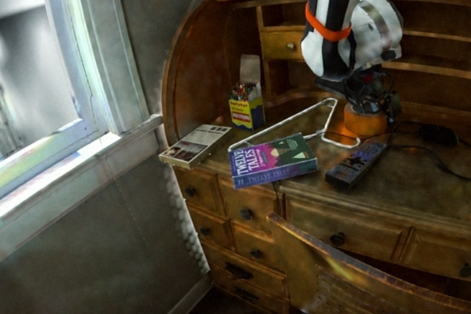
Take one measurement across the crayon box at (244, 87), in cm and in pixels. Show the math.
Actual size ~ 21.2 cm
Endpoints: (242, 54), (248, 130)
Size in pixels = sqrt((248 - 242)**2 + (130 - 54)**2) = 76 px
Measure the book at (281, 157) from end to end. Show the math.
Actual size ~ 16.7 cm
Endpoints: (231, 170), (311, 150)
Size in pixels = sqrt((311 - 231)**2 + (170 - 150)**2) = 82 px
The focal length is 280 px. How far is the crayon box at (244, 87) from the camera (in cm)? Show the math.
Depth = focal length * actual size / size in pixels = 280 * 21.2 / 76 = 78.1 cm
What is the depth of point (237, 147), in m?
0.67
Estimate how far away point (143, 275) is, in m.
0.78
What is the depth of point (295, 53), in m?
0.74
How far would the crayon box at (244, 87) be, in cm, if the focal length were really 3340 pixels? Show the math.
Depth = focal length * actual size / size in pixels = 3340 * 21.2 / 76 = 931.7 cm
